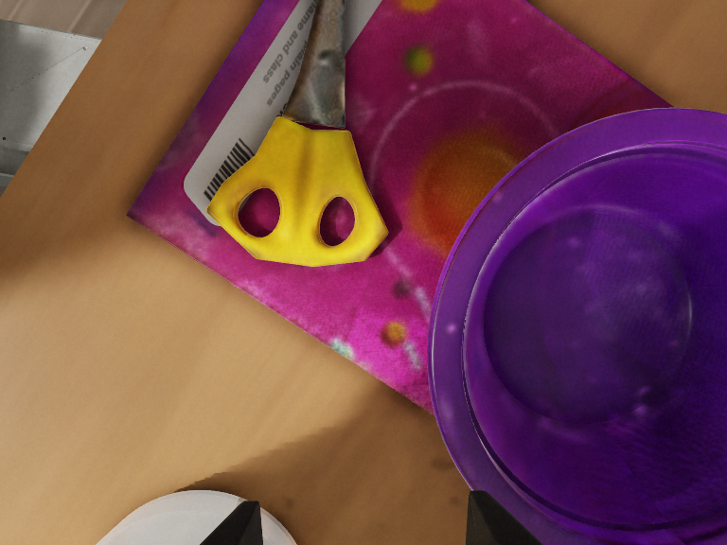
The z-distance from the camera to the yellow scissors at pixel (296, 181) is 24.7 cm.
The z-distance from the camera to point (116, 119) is 25.7 cm.
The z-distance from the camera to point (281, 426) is 27.1 cm.
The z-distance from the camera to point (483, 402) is 23.2 cm.
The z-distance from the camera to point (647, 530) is 21.7 cm.
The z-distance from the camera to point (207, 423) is 27.0 cm.
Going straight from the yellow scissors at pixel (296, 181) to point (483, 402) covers 11.6 cm.
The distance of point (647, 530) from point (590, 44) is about 19.8 cm.
